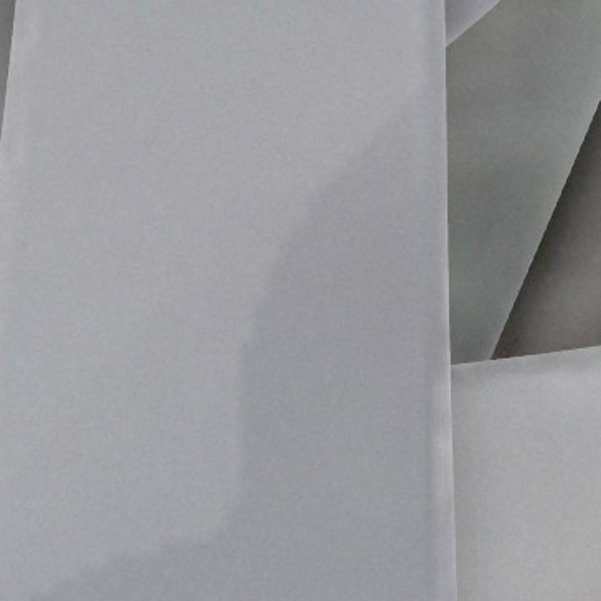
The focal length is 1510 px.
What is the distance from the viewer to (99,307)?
0.087 m

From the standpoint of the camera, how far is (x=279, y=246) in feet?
0.291

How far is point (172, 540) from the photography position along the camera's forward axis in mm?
83

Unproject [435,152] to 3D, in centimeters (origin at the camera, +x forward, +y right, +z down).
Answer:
(9.1, 0.8, -0.9)

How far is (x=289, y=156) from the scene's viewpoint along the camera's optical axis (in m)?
0.090

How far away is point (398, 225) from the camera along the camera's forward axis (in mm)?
89

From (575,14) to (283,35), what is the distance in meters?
0.071

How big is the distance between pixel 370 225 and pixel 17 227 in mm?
21

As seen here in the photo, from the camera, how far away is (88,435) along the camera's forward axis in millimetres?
85

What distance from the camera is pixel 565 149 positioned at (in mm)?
153

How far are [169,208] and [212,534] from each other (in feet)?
0.064

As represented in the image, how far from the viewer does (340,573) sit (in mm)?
83

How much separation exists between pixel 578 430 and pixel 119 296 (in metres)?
0.048

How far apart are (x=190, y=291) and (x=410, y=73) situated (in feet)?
0.063

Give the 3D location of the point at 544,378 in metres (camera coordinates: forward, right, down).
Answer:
(0.122, 0.019, 0.006)

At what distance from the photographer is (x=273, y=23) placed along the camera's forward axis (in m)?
0.093

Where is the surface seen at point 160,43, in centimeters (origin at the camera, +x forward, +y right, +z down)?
(9.3, -0.9, -1.6)
